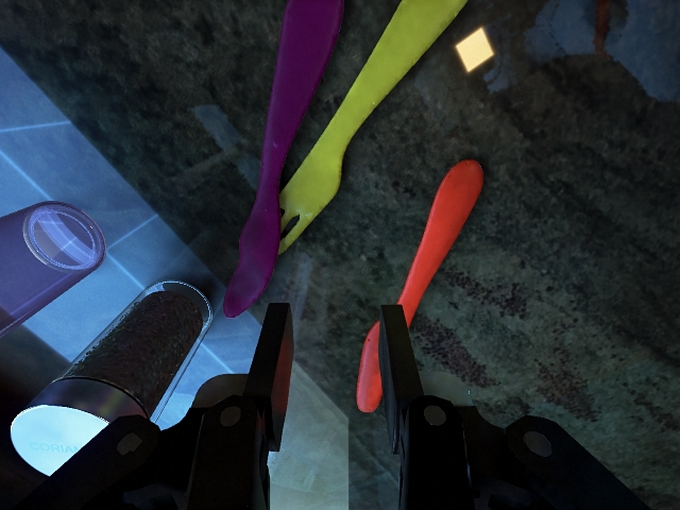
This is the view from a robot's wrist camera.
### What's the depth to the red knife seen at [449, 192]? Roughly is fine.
0.18 m

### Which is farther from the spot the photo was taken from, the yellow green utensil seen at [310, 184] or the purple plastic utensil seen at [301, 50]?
the yellow green utensil

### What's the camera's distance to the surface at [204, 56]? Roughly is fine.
0.16 m

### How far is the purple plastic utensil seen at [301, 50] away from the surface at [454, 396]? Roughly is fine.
0.15 m

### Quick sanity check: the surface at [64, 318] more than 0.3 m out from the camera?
nope

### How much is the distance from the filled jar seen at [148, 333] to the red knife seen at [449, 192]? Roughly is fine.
0.16 m

